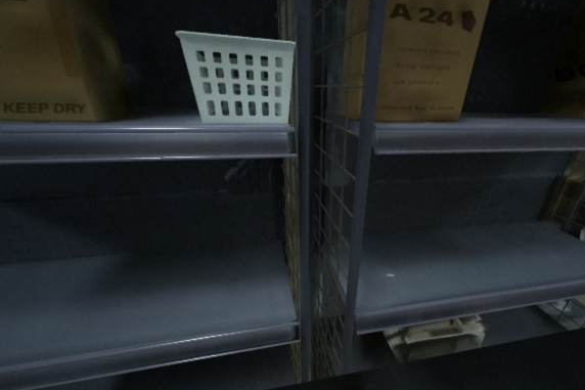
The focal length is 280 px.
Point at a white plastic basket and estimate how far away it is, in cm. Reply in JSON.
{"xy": [246, 46], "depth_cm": 30.4}
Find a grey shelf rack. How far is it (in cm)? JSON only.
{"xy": [510, 158], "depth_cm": 71.1}
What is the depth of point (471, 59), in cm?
36.8
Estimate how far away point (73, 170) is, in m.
0.539
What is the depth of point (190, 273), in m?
0.575
